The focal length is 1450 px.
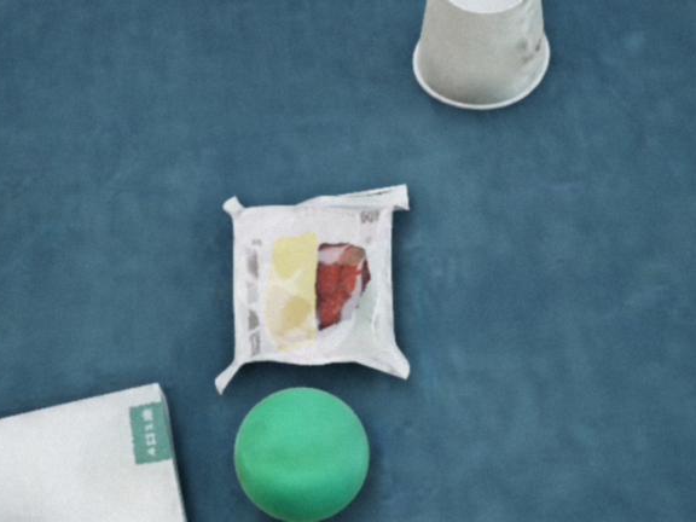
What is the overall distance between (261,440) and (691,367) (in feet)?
0.721

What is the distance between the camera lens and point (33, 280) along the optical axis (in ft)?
2.468

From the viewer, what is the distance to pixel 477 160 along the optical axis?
2.525 feet

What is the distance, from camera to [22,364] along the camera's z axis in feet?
2.406

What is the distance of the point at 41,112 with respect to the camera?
2.606ft

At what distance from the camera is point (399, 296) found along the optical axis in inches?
29.10

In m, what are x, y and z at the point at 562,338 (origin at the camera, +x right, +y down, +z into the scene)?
(0.107, 0.039, 0.725)

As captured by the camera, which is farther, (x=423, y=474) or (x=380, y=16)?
(x=380, y=16)

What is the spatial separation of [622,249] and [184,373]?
232mm

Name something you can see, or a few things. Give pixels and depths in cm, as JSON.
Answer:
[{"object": "white snack packet", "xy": [282, 274], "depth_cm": 71.8}, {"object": "green ball", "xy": [295, 465], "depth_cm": 64.5}]

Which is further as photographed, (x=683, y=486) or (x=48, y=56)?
(x=48, y=56)

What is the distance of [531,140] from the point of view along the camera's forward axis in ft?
2.536

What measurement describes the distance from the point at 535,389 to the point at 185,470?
0.176 meters

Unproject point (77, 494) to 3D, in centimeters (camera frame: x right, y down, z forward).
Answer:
(-12.7, 11.0, 68.0)

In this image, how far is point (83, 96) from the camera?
0.798m

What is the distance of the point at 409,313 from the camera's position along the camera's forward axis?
735 mm

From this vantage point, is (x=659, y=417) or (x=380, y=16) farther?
(x=380, y=16)

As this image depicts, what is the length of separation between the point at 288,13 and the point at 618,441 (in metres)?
0.301
